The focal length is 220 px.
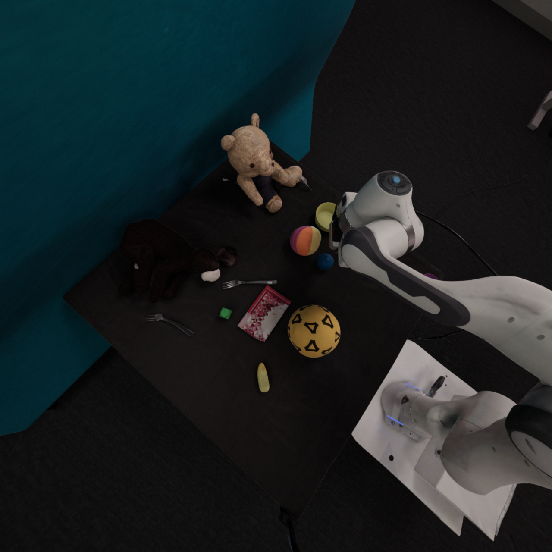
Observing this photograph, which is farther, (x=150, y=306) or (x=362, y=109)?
(x=362, y=109)

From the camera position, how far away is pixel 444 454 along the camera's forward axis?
548 mm

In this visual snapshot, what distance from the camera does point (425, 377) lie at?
91.9 centimetres

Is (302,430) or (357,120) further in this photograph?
(357,120)

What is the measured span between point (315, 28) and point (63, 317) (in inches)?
53.02

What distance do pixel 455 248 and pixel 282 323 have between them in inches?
63.70

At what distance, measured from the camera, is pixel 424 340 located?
4.627 ft

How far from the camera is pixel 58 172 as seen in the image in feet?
1.398

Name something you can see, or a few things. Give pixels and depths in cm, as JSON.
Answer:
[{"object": "dark brown plush toy", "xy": [137, 242], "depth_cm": 63.5}, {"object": "tan teddy bear", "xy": [240, 147], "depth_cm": 66.1}, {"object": "multicoloured ball", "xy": [308, 236], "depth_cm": 74.5}]

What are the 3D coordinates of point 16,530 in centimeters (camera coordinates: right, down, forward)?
(-112.5, 110.2, 94.4)

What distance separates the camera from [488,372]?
1.411 meters

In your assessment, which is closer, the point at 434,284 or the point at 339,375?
the point at 434,284

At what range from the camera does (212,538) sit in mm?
1022

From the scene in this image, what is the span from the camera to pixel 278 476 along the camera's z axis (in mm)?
648

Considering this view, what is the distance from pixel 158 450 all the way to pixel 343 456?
0.958 meters

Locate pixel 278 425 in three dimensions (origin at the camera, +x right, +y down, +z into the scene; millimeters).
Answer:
(7, 469, 682)

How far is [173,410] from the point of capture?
44.56 inches

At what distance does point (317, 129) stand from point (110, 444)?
2.402m
